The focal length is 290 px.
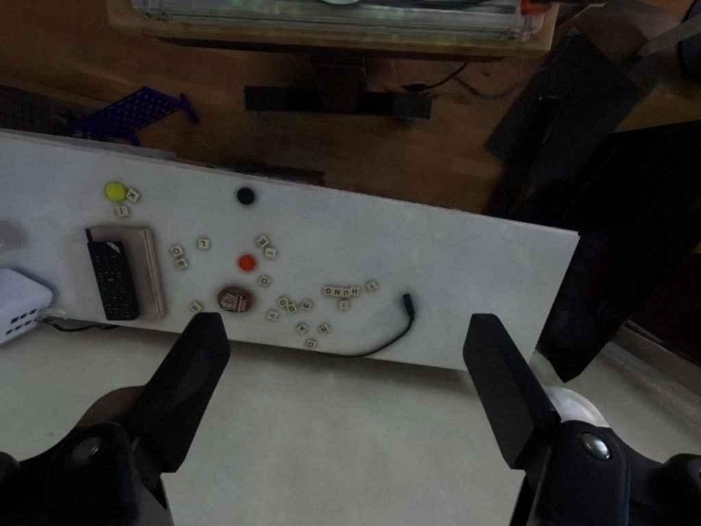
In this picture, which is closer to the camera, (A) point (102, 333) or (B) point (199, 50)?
(A) point (102, 333)

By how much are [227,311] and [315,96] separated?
737mm

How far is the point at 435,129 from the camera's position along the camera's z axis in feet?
3.62

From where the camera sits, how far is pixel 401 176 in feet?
3.78

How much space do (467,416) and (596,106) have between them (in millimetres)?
1226

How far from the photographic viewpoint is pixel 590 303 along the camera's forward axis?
2.733ft

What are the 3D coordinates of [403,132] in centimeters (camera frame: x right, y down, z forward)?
(20.3, -49.9, 110.6)

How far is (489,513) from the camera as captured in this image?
18.41 inches

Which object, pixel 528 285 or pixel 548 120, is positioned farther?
pixel 548 120

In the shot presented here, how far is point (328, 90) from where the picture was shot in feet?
2.36

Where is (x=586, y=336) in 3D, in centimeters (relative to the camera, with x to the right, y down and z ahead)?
(64.9, 20.3, 79.5)

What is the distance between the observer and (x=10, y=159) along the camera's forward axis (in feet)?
1.74

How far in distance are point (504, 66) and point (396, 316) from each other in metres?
1.03

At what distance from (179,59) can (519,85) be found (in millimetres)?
1230

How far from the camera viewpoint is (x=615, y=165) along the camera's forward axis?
0.99 meters

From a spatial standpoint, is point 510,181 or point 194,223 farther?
point 510,181

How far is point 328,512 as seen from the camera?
16.29 inches
